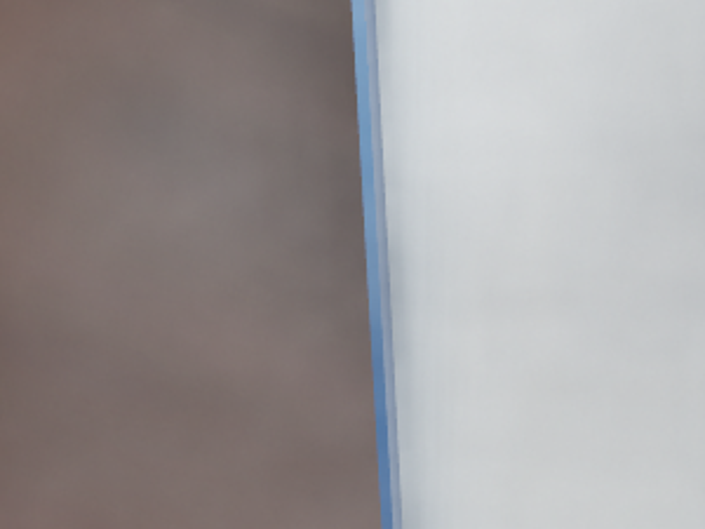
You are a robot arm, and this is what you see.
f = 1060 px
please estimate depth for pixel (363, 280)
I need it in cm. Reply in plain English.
The depth of pixel (363, 280) is 27.1 centimetres.
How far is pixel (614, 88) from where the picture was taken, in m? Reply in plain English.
The depth of pixel (614, 88) is 0.093 metres.
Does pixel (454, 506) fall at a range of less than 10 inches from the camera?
yes
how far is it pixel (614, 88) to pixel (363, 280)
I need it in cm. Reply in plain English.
A string stretched from pixel (614, 88) to pixel (363, 280) would measure 18.0 centimetres.
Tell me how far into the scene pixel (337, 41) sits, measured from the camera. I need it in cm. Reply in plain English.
From the viewpoint of this photo, pixel (337, 41) is 25.5 centimetres away.
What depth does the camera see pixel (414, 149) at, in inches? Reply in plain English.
Pixel (414, 149) is at a depth of 3.9 inches.
